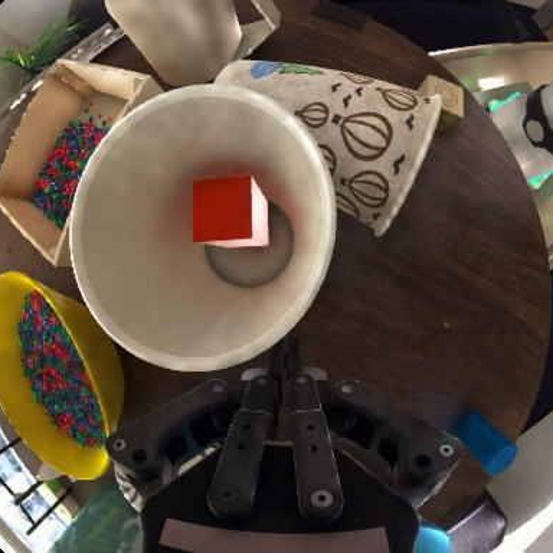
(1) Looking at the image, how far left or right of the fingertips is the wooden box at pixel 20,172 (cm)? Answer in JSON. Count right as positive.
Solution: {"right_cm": -24.3}
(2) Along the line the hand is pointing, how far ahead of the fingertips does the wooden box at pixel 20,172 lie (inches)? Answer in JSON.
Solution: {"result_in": 1.4}
